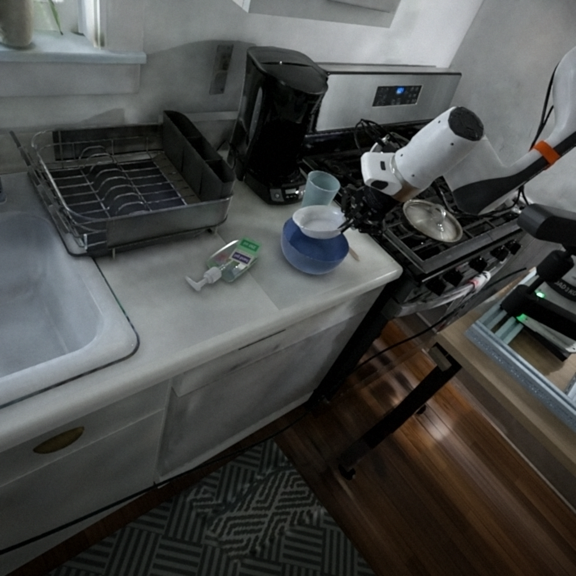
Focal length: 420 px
Determine whether the grey dish rack located at (199, 219) is positioned farther from the camera than the stove grate located at (428, 266).
Answer: no
Guess how far the cutlery caddy located at (199, 160) is from the lens.
Answer: 966 mm
What distance separates the spot at (15, 174) from the camera?
Answer: 949 mm
Which is the more distant of the spot at (507, 287) and the black coffee maker located at (260, 120)?
Answer: the spot at (507, 287)
For this image, determine the depth of the spot at (354, 485).
Answer: 1655 mm
Depth-wise, which is further back, the spot at (85, 563) or the spot at (319, 448)?
Answer: the spot at (319, 448)
What distance is the spot at (552, 298) from the camera at?
Answer: 1069 mm
